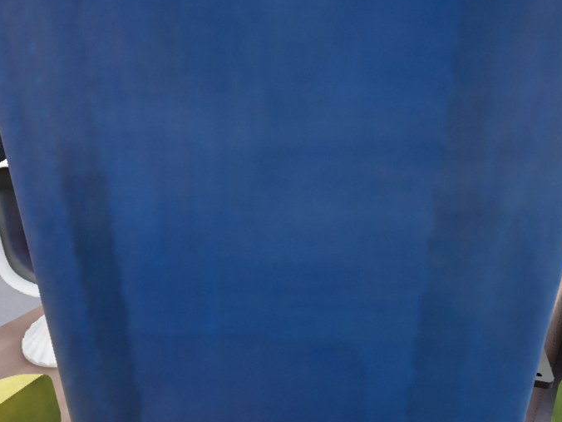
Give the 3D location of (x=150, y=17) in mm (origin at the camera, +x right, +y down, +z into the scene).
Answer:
(-8, -11, 27)

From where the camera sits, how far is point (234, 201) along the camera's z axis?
0.032 meters

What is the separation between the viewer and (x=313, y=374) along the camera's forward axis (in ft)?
0.126

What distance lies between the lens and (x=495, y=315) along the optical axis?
1.39 inches

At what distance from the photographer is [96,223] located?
1.31 inches

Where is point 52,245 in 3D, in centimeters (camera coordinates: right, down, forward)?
(-1.7, 0.3, 3.5)

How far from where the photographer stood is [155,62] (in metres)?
0.028

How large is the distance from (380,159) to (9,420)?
81mm

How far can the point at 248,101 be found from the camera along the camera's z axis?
1.13 inches

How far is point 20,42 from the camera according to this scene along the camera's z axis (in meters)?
0.028

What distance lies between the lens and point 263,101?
2.9 cm

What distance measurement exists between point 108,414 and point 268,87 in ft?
0.105

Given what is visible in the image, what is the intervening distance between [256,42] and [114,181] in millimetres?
14
